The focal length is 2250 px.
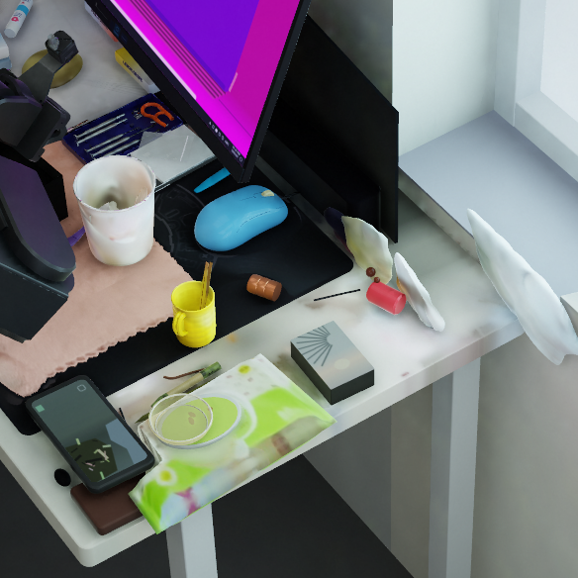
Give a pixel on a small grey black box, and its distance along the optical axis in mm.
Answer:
[320,348], 2456 mm

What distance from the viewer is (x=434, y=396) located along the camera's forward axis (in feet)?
8.70

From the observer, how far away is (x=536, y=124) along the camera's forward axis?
264.6 centimetres

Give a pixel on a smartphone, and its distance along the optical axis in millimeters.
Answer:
[83, 429], 2395 millimeters

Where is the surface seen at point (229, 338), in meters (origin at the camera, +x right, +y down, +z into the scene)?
(-0.067, 0.056, 2.507)

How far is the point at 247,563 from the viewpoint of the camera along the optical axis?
10.495 ft

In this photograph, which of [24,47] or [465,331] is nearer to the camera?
[465,331]

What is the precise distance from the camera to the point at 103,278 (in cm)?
257.4

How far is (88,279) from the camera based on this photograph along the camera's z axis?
2.57 meters

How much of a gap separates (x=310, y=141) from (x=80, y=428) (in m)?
0.47

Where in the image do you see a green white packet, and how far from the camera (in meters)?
(274, 409), 2.393 meters

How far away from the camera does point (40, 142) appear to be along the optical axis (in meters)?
2.51

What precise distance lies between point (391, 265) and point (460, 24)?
29.6cm

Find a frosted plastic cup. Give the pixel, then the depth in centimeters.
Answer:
(122, 219), 252.3 centimeters

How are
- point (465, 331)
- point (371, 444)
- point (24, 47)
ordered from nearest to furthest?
point (465, 331), point (24, 47), point (371, 444)

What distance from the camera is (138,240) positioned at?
8.403 ft

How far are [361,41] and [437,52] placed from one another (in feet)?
0.29

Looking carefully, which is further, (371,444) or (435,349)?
(371,444)

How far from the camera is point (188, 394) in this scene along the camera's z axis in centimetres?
239.1

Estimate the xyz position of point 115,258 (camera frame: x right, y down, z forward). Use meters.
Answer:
(-0.199, -0.035, 2.575)

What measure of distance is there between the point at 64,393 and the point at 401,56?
1.779 ft
